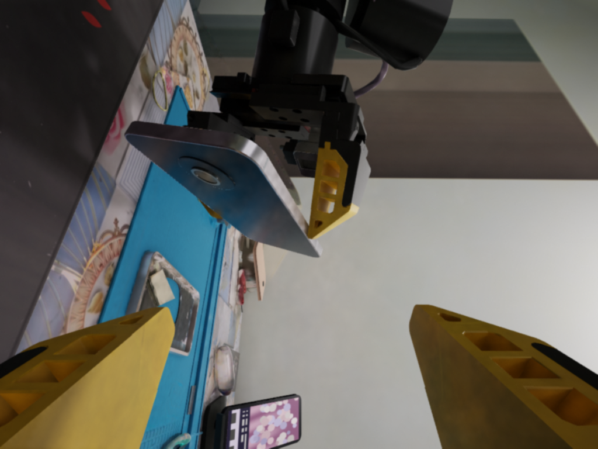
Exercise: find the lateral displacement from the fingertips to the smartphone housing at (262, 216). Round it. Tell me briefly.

0.02 m left.

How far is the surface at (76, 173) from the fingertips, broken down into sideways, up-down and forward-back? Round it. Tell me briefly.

Move 0.14 m left, 0.03 m up and 0.09 m forward.

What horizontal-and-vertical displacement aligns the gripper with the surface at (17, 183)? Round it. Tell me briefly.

About 0.14 m left and 0.03 m up.

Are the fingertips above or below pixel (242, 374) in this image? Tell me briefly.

In the image, the fingertips are above pixel (242, 374).

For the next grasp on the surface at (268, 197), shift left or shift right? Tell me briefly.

I'd say left.

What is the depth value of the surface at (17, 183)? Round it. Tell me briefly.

Around 0.14 m.

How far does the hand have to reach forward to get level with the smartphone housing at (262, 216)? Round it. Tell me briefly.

That'd be 0.08 m.

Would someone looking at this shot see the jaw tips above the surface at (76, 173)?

No.

